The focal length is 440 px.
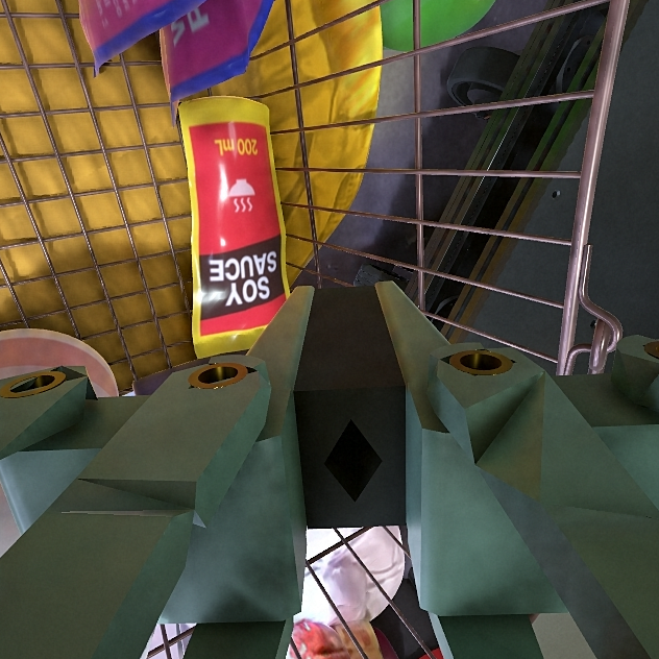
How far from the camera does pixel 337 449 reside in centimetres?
6.4

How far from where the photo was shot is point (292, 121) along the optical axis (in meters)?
0.283

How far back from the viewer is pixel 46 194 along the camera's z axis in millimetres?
236

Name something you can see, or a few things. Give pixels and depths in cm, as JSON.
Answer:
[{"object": "wire basket", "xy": [599, 117], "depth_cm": 13.3}]

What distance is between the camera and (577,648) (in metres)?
1.386

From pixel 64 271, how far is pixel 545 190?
1.373 ft

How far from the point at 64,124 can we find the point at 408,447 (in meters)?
0.259

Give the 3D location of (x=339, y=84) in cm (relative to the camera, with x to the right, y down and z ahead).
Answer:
(0.6, -15.9, 28.7)

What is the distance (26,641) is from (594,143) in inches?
6.58

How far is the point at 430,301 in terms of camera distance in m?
0.562

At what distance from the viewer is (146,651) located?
13.3cm

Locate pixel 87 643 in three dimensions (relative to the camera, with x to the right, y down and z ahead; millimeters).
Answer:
(-11, 14, 19)

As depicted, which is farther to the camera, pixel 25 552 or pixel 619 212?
pixel 619 212

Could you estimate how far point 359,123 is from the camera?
21.0 cm

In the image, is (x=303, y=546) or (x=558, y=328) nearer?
(x=303, y=546)

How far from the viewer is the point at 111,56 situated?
0.595ft

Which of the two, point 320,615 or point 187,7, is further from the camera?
point 320,615

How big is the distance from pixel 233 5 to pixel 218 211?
115 millimetres
